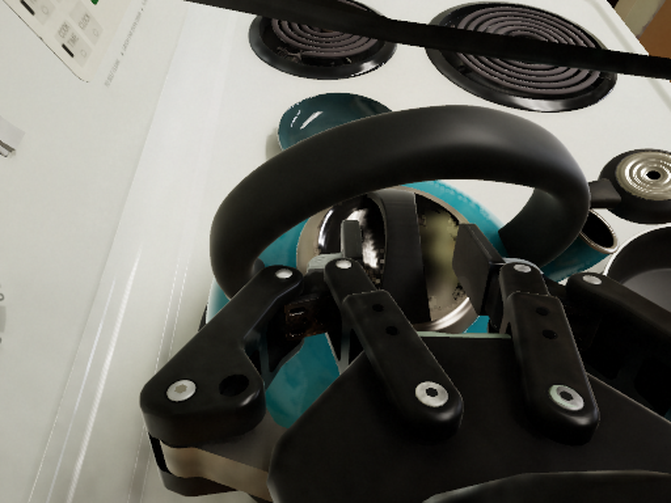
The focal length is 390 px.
Input: Tell me which of the teal kettle seen at (x=338, y=174) and the surface at (x=109, y=59) is more distant from the lens.
[1] the teal kettle seen at (x=338, y=174)
[2] the surface at (x=109, y=59)
Output: [2]
Input: Does the camera see the surface at (x=438, y=140) at a greater distance than the surface at (x=661, y=452)?
[1] No
[2] Yes
Output: [2]
Input: Along the viewing direction, how far away is the surface at (x=634, y=163)?
[1] 25.0 cm
[2] 35.7 cm
[3] 50.8 cm
[4] 17.5 cm
Output: [4]
Input: For this image, determine the depth of the surface at (x=527, y=294).
[1] 18.7 cm
[2] 3.1 cm
[3] 10.2 cm
[4] 5.6 cm
Output: [3]
Input: what is distance of the surface at (x=45, y=245) to the camera
[1] 27.2 cm
[2] 9.2 cm
[3] 46.8 cm
[4] 15.8 cm
Output: [4]
Input: The surface at (x=510, y=216) closer than 20 cm to the lens?
[1] No
[2] Yes
Output: [1]
